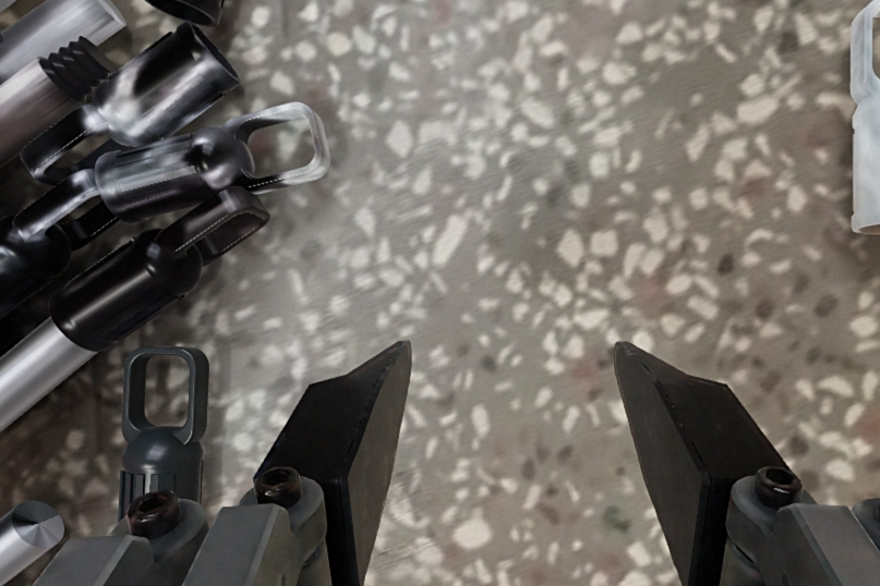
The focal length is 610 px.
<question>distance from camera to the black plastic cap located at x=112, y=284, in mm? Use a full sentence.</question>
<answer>From the lens, the black plastic cap located at x=112, y=284 is about 219 millimeters away.</answer>
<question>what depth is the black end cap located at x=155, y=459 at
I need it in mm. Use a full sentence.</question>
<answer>Judging by eye, the black end cap located at x=155, y=459 is 217 millimeters from the camera.</answer>
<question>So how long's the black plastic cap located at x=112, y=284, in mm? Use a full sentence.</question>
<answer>In real life, the black plastic cap located at x=112, y=284 is about 85 millimeters long.</answer>
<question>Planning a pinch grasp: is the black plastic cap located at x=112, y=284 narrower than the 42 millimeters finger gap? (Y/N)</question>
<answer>Y</answer>
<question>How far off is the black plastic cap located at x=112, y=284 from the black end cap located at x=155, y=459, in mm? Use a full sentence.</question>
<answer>Measured point to point, the black end cap located at x=155, y=459 and the black plastic cap located at x=112, y=284 are 65 millimeters apart.</answer>
